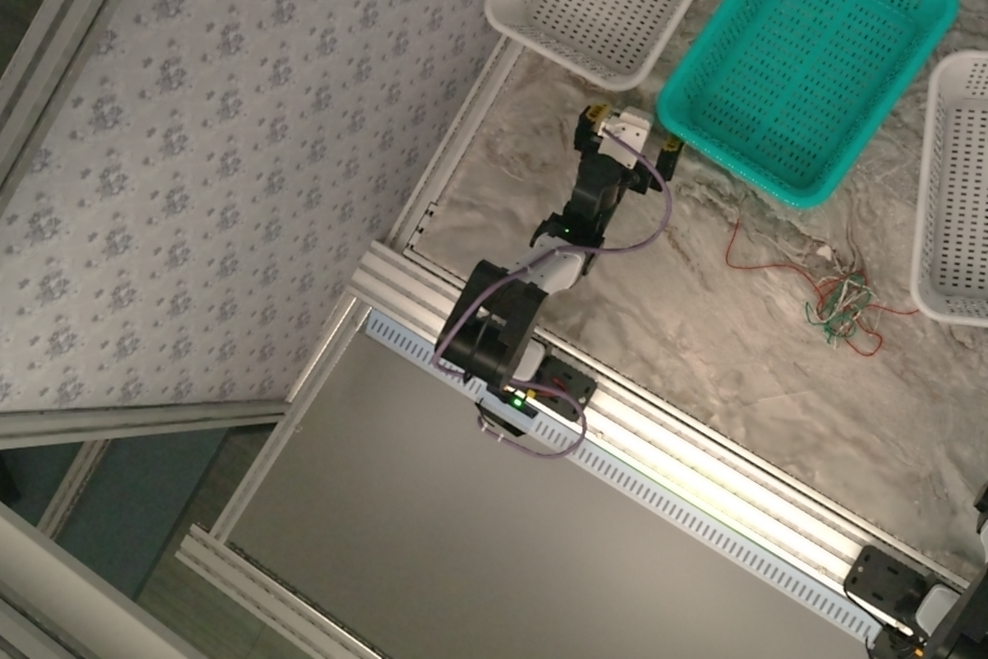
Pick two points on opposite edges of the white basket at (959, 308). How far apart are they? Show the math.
Physical size ≈ 34.6 cm
Edges: (948, 55), (948, 323)
Apparent size = 323 − 55 = 268 px
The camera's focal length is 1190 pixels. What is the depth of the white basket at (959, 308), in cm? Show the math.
Distance from the camera = focal length × physical size ÷ apparent size = 1190 × 34.6 ÷ 268 = 153.6 cm
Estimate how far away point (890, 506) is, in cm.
161.1
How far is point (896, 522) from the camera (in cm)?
160.6
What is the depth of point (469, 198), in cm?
181.0
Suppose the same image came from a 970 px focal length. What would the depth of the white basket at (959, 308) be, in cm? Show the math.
Distance from the camera = focal length × physical size ÷ apparent size = 970 × 34.6 ÷ 268 = 125.2 cm
